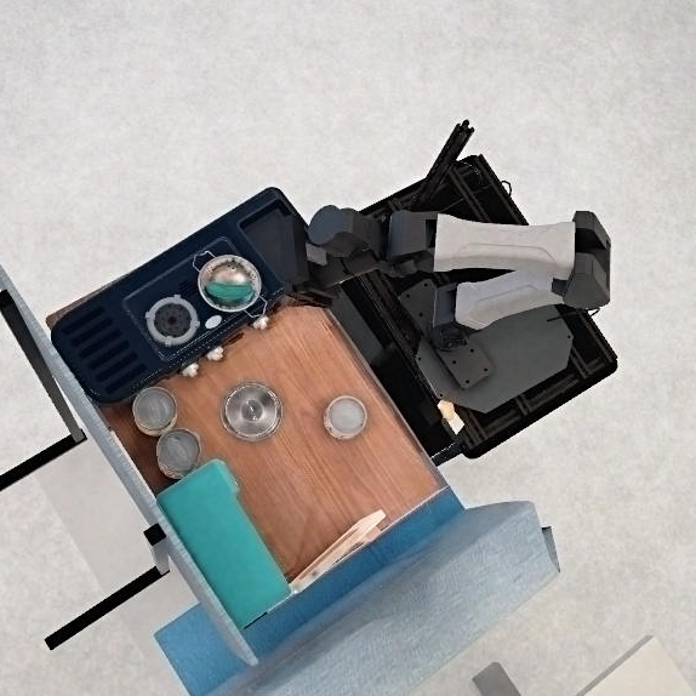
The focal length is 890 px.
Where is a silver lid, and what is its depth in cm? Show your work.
Position in the image: (246, 416)
Edges: (220, 411), (282, 411)
Size in pixels = 282 - 220 = 62 px
Actual size ≈ 9.9 cm
Depth = focal length × actual size / size in pixels = 890 × 9.9 / 62 = 142.1 cm
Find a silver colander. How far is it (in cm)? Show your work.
Position in the image: (224, 304)
Edges: (224, 311), (235, 255)
Size in pixels = √((235 - 224)² + (311 - 255)²) = 57 px
Actual size ≈ 9.2 cm
Depth = focal length × actual size / size in pixels = 890 × 9.2 / 57 = 143.6 cm
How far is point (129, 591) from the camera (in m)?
2.001
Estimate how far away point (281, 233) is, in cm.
121.5
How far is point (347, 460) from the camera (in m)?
1.447
